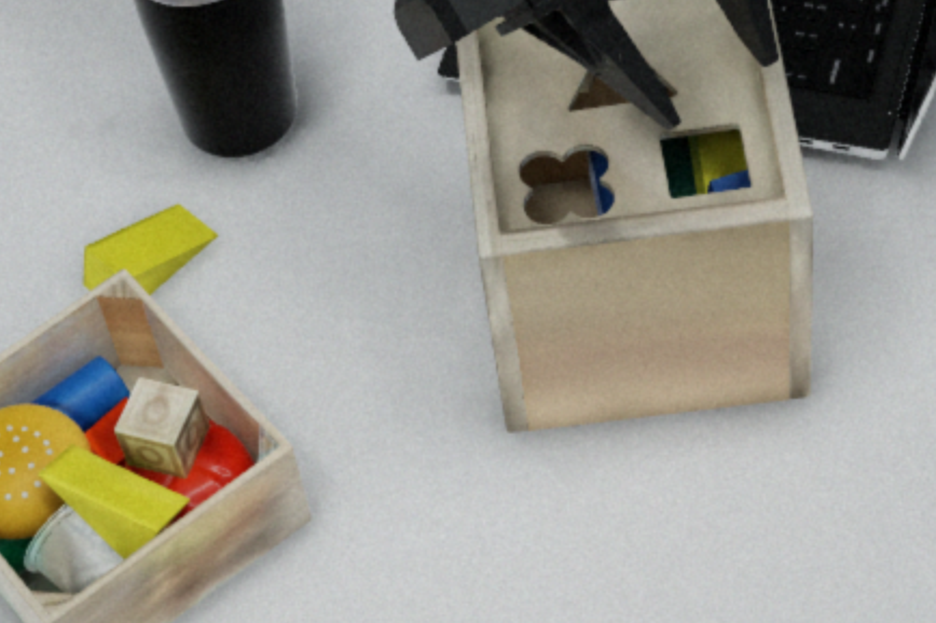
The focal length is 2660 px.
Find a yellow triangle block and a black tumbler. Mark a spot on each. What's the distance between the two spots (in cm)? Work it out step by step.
Yellow triangle block: pixel (128, 248), depth ~ 128.5 cm
Black tumbler: pixel (244, 61), depth ~ 126.7 cm
Offset across the image ~ 10.7 cm
Depth offset = 128.5 - 126.7 = 1.8 cm
Distance = sqrt(offset across the image**2 + depth offset**2) = sqrt(10.7**2 + 1.8**2) = 10.9 cm
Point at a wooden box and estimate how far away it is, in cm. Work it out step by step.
Pixel: (147, 341)
Edge pixels: (13, 343), (200, 600)
Apparent size = sqrt((200 - 13)**2 + (600 - 343)**2) = 318 px
Physical size ~ 14.4 cm
Depth = focal length * physical size / apparent size = 2660 * 14.4 / 318 = 120.5 cm
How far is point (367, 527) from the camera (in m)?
1.197
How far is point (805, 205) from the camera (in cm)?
109.8
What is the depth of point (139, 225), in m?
1.301
